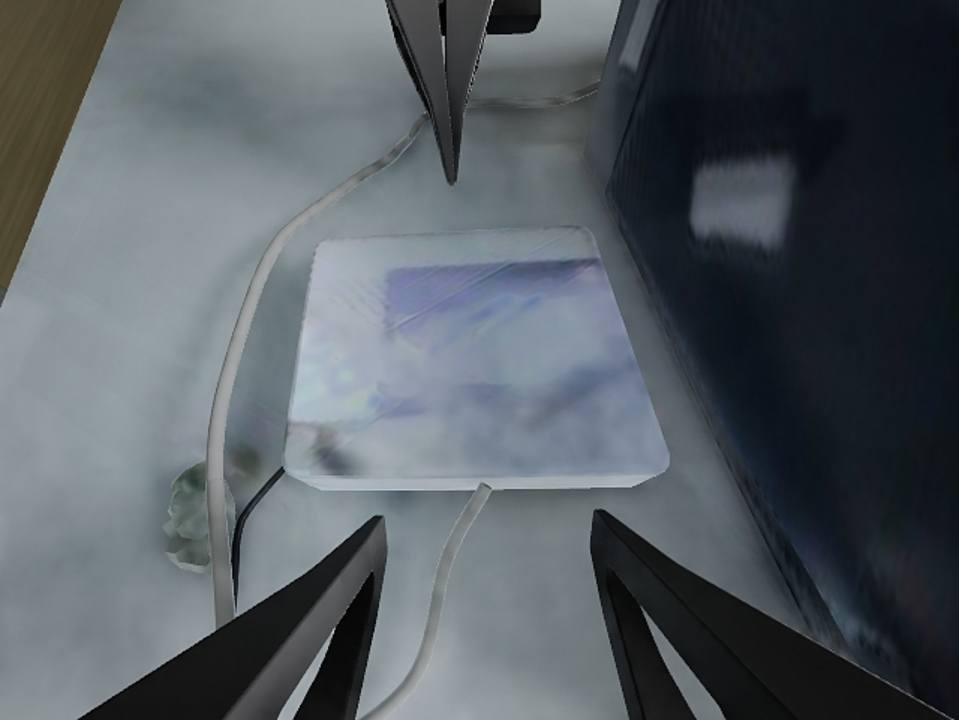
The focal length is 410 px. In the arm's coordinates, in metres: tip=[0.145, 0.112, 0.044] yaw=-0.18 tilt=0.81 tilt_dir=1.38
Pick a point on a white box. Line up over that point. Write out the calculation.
White box: pixel (400, 363)
Where the gripper would land: (483, 541)
Offset right in the picture ≈ -0.034 m
Offset up in the picture ≈ 0.065 m
Picture right, in the arm's axes = (cos(yaw), sin(yaw)) = (cos(-0.18), sin(-0.18)) = (0.984, -0.179)
Picture up, in the arm's axes = (-sin(yaw), cos(yaw)) = (0.179, 0.984)
Move = offset right · picture right + offset up · picture up = -0.034 · (0.984, -0.179) + 0.065 · (0.179, 0.984) = (-0.022, 0.070) m
Target = tip + move = (0.145, 0.112) + (-0.022, 0.070) = (0.123, 0.182) m
Distance to move = √((-0.022)² + 0.070²) = 0.073 m
Lined up before moving (within 0.02 m)? 0.073 ≥ 0.02, so no
